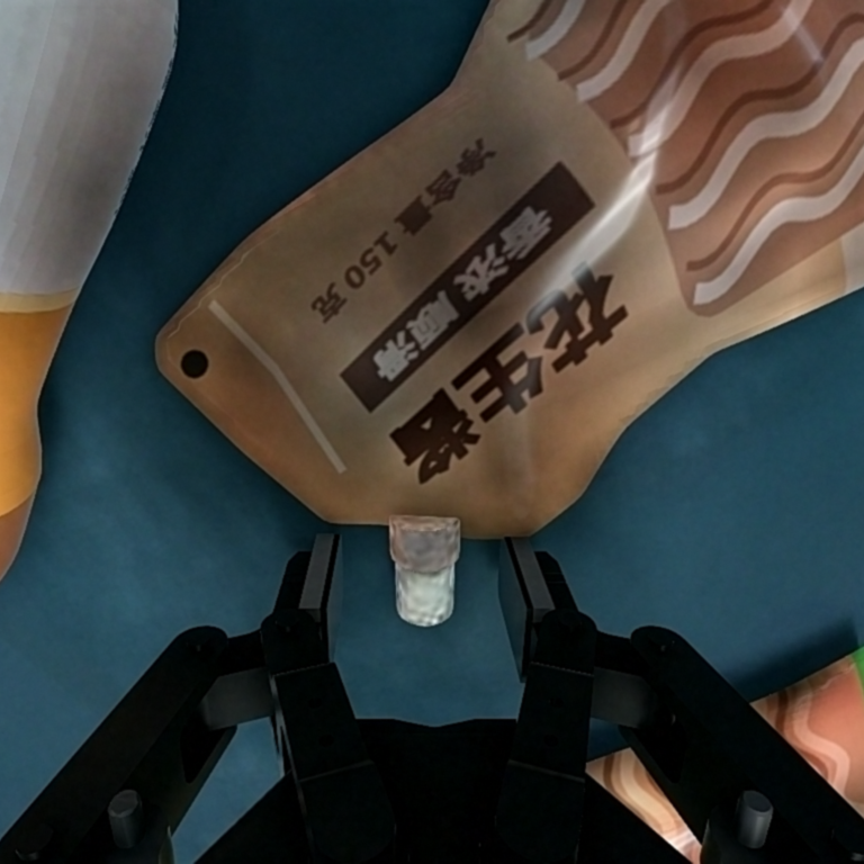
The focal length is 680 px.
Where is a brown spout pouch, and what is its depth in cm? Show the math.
Pixel: (323, 343)
Endpoints: (456, 72), (681, 378)
Size in the image = √((681 − 456)² + (378 − 72)²) = 380 px
Physical size ≈ 8.8 cm
Depth = focal length × physical size ÷ size in the image = 680 × 8.8 ÷ 380 = 15.7 cm
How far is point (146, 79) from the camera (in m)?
0.124
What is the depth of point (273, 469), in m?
0.184
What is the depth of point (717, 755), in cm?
12.1
